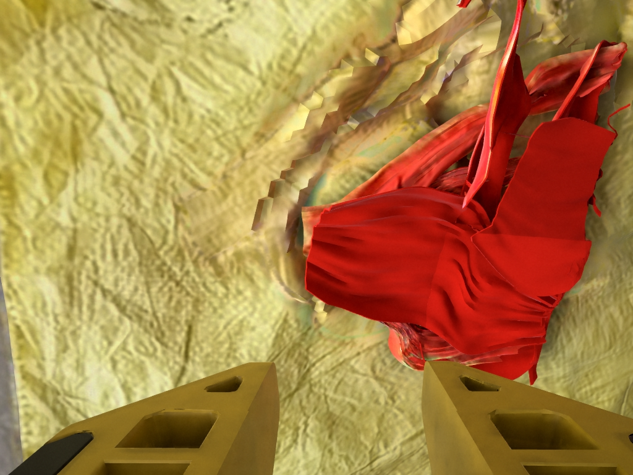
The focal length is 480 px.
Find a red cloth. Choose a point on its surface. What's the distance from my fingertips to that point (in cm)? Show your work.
Where the fingertips would meet: pixel (349, 383), depth ≈ 9.4 cm
Red cloth: pixel (497, 323), depth ≈ 22.6 cm
Forward = object depth - fingertip depth = 22.6 - 9.4 = 13.2 cm
Right of the fingertips ≈ 7.9 cm
Down from the fingertips ≈ 1.2 cm
Distance = √(forward² + right² + down²) = √(13.2² + 7.9² + 1.2²) = 15.4 cm
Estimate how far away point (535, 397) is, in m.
0.073
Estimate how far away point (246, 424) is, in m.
0.070
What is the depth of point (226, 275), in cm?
20.6
